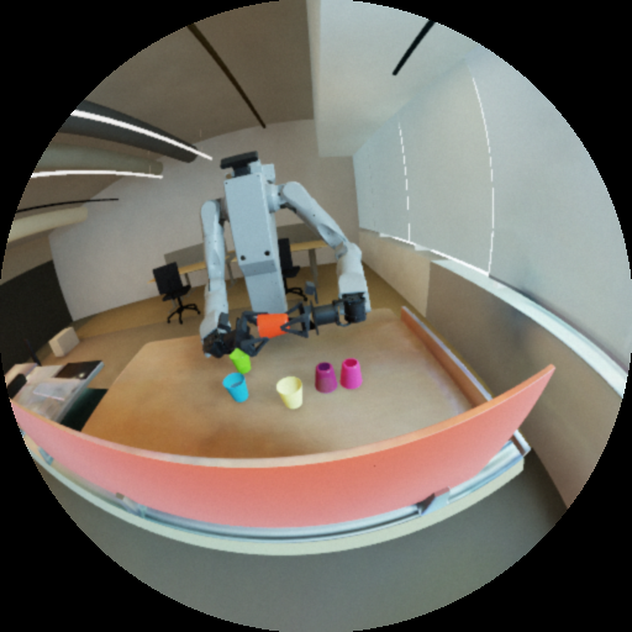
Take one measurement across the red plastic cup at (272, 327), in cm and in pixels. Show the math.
Physical span ≈ 6.6 cm
Edge pixels: (272, 313), (272, 336)
Span in pixels = 336 − 313 = 23 px
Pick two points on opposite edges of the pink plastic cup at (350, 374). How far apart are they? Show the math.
Physical span ≈ 10.3 cm
Edge pixels: (350, 357), (350, 388)
Span in pixels = 388 − 357 = 31 px
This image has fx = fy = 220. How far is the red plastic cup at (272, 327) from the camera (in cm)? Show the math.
Distance from the camera = focal length × physical span / span in pixels = 220 × 6.6 / 23 = 63.1 cm
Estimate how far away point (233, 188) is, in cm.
82.2
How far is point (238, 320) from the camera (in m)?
0.648
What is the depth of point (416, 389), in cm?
63.7
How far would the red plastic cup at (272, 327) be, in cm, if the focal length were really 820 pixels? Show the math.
Distance from the camera = focal length × physical span / span in pixels = 820 × 6.6 / 23 = 235.3 cm
